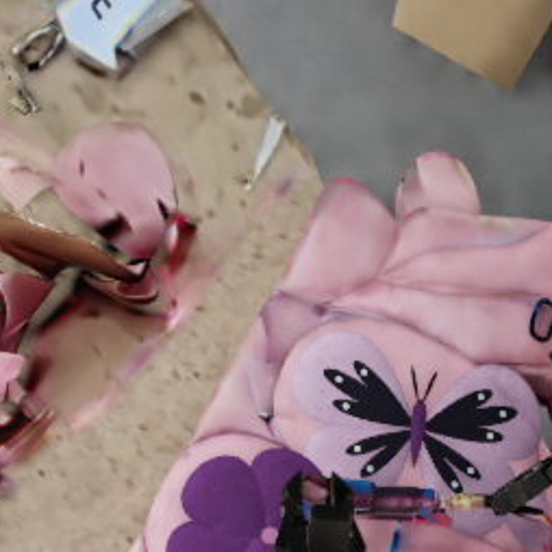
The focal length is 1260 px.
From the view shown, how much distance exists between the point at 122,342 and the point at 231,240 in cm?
24.5

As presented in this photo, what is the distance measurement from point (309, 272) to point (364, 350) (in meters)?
0.146

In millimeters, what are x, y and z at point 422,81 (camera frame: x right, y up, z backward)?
(386, 509, -3368)

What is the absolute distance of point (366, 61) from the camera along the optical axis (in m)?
3.367

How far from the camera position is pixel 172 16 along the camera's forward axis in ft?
7.029

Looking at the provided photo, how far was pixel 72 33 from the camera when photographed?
2.061 m

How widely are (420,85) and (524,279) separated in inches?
59.26

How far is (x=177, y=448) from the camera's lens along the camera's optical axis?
6.016 feet

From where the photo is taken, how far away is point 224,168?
6.719 ft

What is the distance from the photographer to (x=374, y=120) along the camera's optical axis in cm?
329.3

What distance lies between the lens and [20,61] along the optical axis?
6.803ft

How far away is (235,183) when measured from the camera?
2.039 metres

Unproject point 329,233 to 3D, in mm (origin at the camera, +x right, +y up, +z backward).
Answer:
(81, 64, -1930)

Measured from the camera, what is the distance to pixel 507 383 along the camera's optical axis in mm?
1877

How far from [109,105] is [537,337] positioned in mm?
776

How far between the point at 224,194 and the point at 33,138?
31.4 cm

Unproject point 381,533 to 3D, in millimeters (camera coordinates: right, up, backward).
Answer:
(146, -356, -1722)
